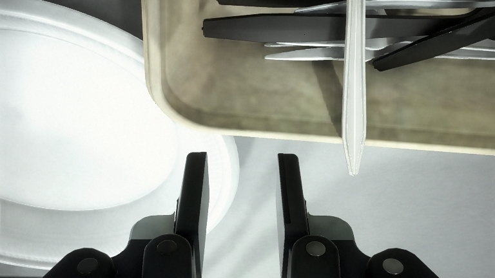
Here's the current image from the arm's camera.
Does reaching the plastic fork at pixel x=323, y=54 mean moving the hand left or right? Right.
For alignment with the white plastic spoon at pixel x=350, y=101, what lateral step should the arm take? Round it. Right by 2 in.
from the fingertips, is the black plastic utensil at pixel x=312, y=31 under 2 in away
(Y/N) N.
Please say distance from gripper finger tip until pixel x=124, y=103. Round it. 5 in.
